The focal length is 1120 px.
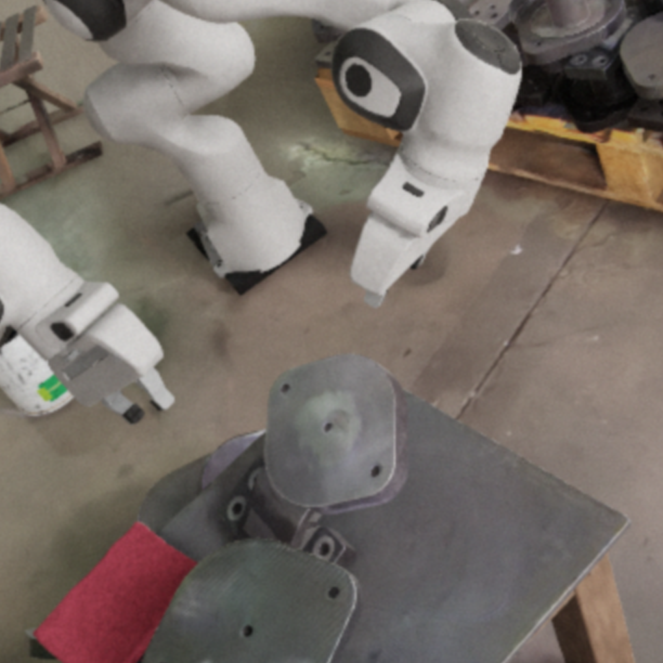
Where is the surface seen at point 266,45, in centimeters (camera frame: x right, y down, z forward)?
(-13.4, -58.8, 227.9)

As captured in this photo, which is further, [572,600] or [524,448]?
[524,448]

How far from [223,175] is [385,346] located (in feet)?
1.149

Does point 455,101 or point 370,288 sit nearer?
point 455,101

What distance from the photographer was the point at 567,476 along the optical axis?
1.322m

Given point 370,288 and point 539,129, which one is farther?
point 539,129

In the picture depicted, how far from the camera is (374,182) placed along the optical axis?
6.016ft

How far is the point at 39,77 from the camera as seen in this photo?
8.455 ft

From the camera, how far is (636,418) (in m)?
1.336

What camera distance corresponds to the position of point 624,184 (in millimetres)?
1543

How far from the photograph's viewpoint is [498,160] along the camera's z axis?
1721 millimetres

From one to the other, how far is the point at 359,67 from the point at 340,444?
34.9cm

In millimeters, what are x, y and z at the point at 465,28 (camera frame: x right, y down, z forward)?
(121, -274, 996)

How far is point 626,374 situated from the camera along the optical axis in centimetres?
138.4

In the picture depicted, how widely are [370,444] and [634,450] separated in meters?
0.495

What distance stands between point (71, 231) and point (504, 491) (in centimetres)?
132.6

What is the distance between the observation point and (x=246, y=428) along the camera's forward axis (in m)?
1.575
